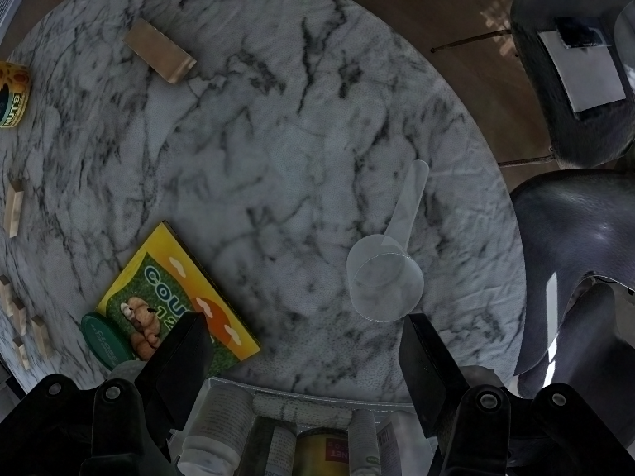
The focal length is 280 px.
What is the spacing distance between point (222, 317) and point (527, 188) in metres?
0.54

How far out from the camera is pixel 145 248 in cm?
20.7

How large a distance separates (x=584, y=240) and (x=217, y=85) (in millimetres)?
724

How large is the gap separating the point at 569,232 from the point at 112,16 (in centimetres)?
83.3

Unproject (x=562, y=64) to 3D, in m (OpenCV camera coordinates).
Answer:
(0.542, -0.385, 0.358)

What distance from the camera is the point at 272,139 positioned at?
188 mm

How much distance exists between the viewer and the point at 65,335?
0.26 metres

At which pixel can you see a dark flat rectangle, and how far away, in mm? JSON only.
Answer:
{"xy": [566, 45], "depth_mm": 335}

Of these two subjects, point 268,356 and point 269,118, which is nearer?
point 269,118

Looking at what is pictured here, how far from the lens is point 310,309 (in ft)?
0.73

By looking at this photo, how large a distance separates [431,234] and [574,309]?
29.67 inches

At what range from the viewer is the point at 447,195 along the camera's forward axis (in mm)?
192

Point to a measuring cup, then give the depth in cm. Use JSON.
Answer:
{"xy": [389, 252], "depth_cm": 15.6}

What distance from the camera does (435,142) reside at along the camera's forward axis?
18.2 cm

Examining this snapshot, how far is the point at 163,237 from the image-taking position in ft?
0.67

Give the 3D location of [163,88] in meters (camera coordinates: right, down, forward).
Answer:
(-0.124, -0.121, 0.179)

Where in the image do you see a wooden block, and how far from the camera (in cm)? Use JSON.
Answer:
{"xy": [140, 42], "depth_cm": 15.3}

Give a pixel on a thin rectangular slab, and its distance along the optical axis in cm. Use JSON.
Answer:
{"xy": [590, 90], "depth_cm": 36.3}

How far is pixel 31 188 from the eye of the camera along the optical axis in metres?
0.21

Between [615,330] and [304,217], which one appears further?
[615,330]

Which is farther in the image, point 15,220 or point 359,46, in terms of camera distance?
point 15,220

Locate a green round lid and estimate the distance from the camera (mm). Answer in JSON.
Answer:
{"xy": [103, 330], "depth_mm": 231}
